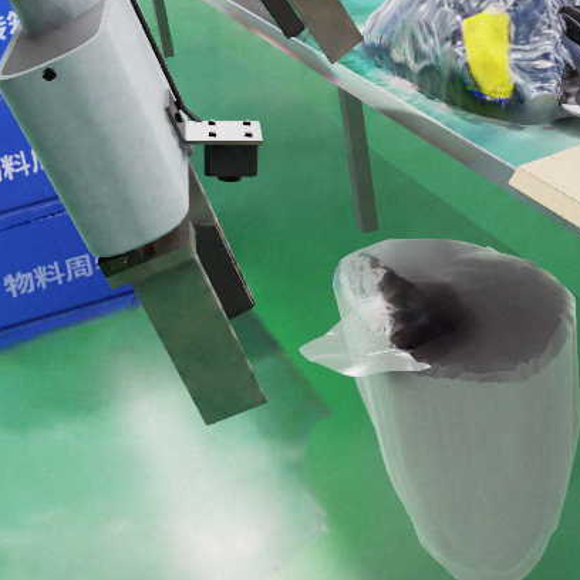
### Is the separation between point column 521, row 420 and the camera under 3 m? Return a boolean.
True

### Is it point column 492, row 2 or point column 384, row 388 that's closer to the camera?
Point column 492, row 2.

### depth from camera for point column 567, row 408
1.51 m.

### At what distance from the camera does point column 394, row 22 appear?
1.46 m.

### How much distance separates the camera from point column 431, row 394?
1.45 m.

